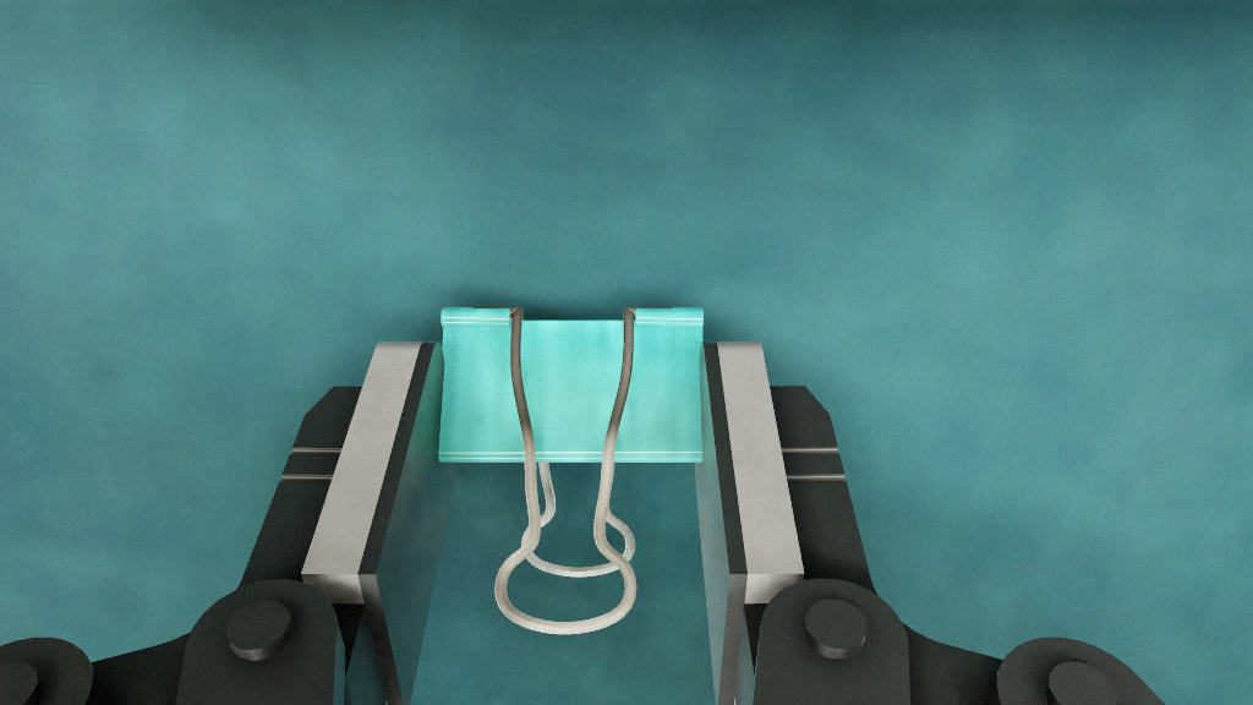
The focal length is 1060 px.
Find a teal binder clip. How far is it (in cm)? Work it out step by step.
Pixel: (625, 378)
Opposite edges: (568, 633), (571, 320)
Size in pixels = sqrt((571 - 568)^2 + (633 - 320)^2) = 313 px
Actual size ≈ 3.7 cm
Distance from the camera = focal length * actual size / size in pixels = 1060 * 3.7 / 313 = 12.5 cm
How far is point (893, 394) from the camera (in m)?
0.150
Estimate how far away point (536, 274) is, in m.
0.144
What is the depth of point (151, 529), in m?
0.160
